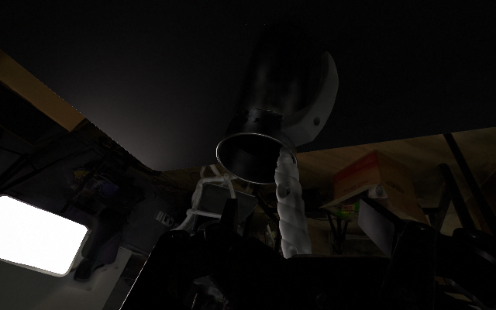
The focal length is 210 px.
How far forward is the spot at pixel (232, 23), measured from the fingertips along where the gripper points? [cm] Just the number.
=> 21.6
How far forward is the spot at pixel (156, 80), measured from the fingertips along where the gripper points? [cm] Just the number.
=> 32.5
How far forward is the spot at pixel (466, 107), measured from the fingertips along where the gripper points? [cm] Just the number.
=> 21.5
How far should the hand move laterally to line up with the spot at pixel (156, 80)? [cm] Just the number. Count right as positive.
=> -23.7
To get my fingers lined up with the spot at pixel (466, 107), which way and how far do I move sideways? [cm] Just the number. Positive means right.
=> 33.0
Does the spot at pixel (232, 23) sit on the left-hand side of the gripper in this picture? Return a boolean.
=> true
